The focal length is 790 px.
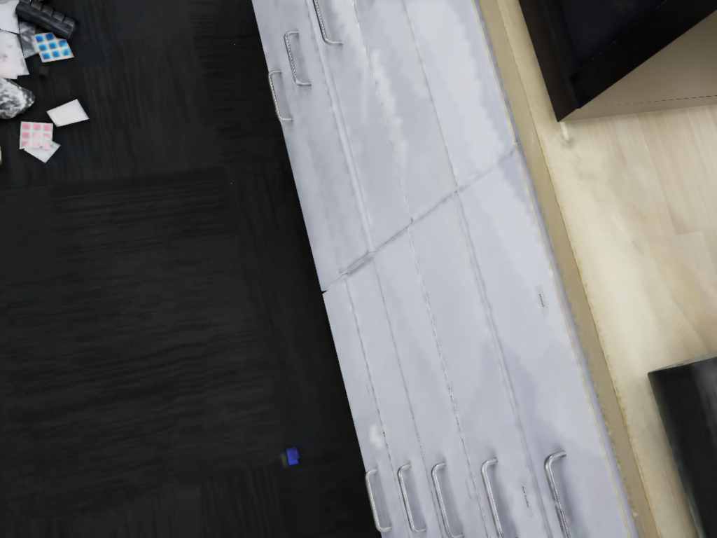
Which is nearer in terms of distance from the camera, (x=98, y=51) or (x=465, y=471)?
(x=465, y=471)

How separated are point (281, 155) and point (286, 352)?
42.2 centimetres

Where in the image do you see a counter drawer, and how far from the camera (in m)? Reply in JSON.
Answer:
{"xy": [461, 511], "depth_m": 1.117}

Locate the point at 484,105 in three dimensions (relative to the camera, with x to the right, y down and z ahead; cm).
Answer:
(14.8, -19.2, 93.1)

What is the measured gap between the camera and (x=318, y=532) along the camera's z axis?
1502mm

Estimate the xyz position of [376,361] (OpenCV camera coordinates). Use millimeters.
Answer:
(30, 156, 1335)

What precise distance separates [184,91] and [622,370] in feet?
3.75

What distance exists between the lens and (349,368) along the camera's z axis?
1.45m

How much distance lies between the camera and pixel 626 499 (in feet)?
2.68

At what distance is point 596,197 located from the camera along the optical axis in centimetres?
85.9

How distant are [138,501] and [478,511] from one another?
64.7 cm

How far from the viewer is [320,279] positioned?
1516 mm

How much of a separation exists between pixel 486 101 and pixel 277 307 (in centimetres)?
78.1

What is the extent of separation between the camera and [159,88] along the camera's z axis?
5.324ft

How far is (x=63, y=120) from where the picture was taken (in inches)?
60.30

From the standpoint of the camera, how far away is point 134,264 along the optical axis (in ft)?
4.96

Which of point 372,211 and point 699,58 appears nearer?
point 699,58

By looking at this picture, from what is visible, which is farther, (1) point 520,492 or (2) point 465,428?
(2) point 465,428
